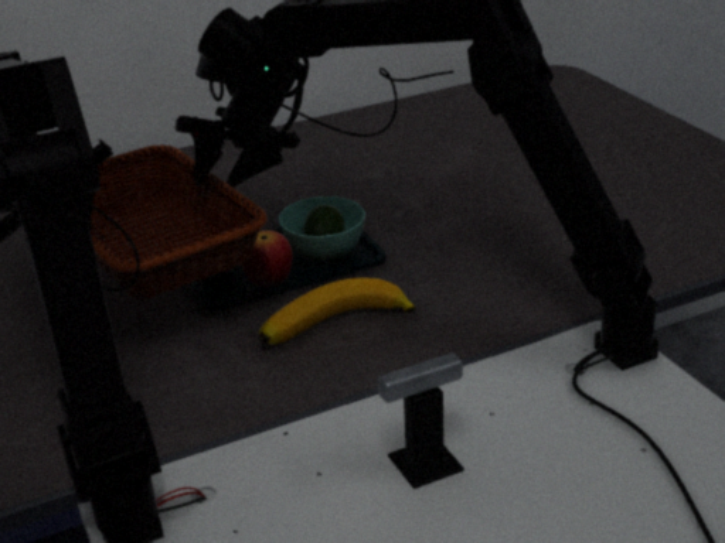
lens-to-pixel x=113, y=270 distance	4 feet
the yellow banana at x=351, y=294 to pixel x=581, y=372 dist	1 foot
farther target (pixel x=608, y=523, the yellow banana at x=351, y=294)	the yellow banana at x=351, y=294
